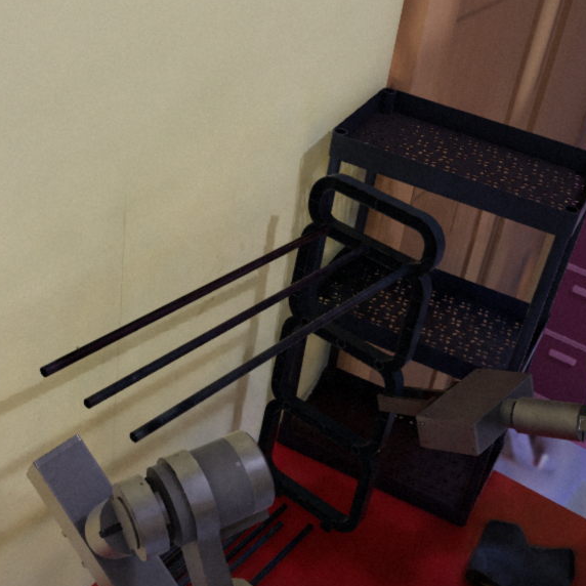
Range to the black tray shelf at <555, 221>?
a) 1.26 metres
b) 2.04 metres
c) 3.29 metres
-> a
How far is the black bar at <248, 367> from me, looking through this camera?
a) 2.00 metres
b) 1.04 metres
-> b
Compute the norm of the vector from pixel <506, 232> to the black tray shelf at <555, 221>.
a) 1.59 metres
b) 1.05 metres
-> b
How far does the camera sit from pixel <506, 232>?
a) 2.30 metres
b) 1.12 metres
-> a
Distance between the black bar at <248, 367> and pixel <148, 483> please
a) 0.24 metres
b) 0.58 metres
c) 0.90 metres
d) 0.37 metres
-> d
